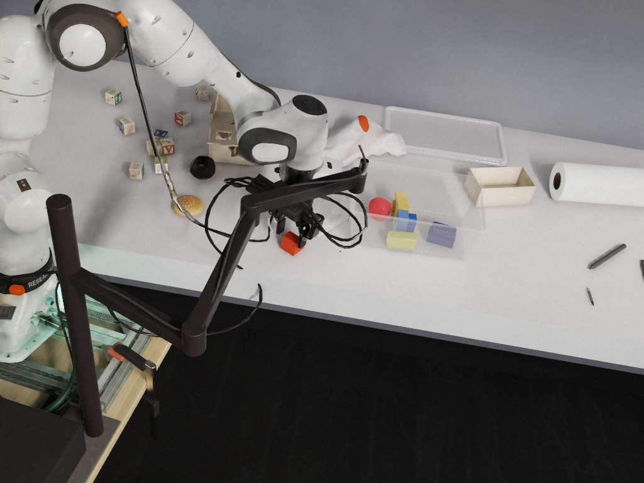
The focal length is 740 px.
Which of the point at 181,96 and the red block at 288,244 is the camera farther from? Answer: The point at 181,96
Which of the point at 366,16 and the point at 548,441 is the camera farther from? Answer: The point at 548,441
Which of the paper roll at 631,192 and the point at 312,345 is the camera farther from? Answer: The point at 312,345
Which of the plastic lid at 488,145 and the point at 158,9 is the camera farther from? Answer: The plastic lid at 488,145
Which of the point at 83,121 and the point at 207,411 is the camera farther from? Answer: The point at 207,411
Distance, the point at 312,345 to the red block at 288,244? Answer: ~1.25 meters
distance from the point at 548,441 to the point at 181,96? Answer: ~1.74 meters
how far the point at 83,121 from the paper roll at 631,192 Answer: ~1.42 meters
